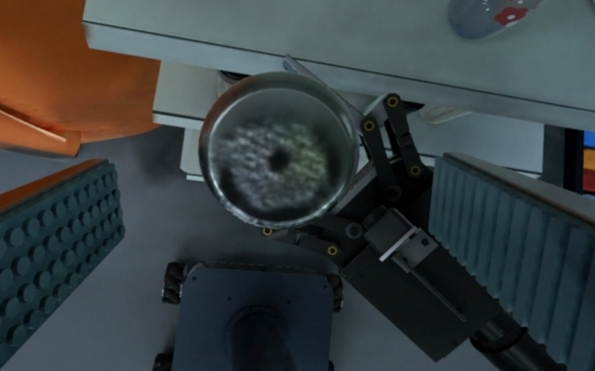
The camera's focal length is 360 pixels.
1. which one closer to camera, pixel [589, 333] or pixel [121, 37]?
pixel [589, 333]
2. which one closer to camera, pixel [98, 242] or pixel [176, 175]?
pixel [98, 242]
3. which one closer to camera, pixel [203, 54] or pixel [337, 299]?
pixel [203, 54]
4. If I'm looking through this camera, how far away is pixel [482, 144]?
846 mm
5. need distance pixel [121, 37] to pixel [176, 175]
1059 mm
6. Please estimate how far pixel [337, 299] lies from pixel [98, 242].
1299 mm
